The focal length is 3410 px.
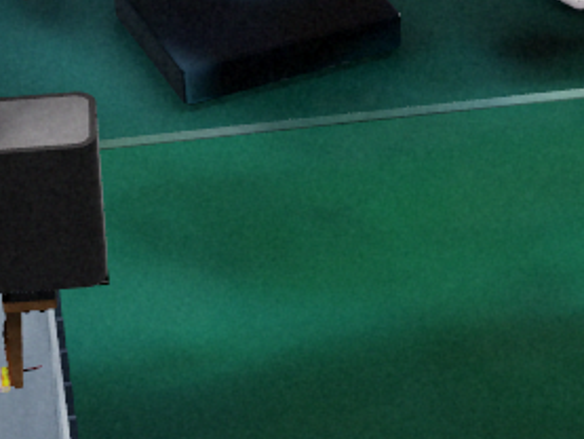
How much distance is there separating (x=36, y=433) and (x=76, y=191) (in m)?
0.302

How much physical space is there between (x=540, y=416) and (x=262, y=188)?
289 mm

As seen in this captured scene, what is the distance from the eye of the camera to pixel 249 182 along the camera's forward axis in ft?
7.176

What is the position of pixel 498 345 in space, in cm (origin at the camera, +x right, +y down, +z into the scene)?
(12.3, 7.5, 204.0)

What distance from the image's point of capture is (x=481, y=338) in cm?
204.6

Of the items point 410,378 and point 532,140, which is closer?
point 410,378

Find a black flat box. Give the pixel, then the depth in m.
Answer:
(232,43), 2.265 m

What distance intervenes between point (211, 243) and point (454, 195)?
0.159m

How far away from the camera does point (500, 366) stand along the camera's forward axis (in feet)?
6.639

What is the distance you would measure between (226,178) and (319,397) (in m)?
0.236

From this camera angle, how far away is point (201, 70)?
7.364 ft

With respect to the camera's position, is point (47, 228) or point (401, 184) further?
point (401, 184)

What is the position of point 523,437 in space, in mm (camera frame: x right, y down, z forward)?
(133, 126, 1969)

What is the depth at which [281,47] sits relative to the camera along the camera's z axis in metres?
2.262

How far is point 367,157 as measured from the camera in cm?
220.6

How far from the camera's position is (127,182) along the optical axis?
2.192 meters

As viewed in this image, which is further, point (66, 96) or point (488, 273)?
point (488, 273)

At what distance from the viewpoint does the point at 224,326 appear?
2065mm
